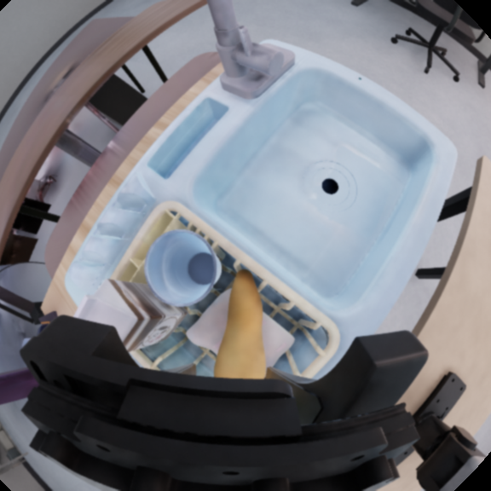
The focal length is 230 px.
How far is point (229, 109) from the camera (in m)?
0.19
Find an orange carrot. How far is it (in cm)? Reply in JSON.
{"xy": [245, 349], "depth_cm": 15.8}
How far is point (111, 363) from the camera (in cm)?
3.5
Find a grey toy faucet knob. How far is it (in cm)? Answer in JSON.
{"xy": [255, 60], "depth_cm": 14.2}
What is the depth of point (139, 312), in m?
0.13
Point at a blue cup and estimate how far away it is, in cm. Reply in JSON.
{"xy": [168, 266], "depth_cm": 17.0}
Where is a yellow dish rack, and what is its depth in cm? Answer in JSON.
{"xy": [157, 220], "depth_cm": 18.7}
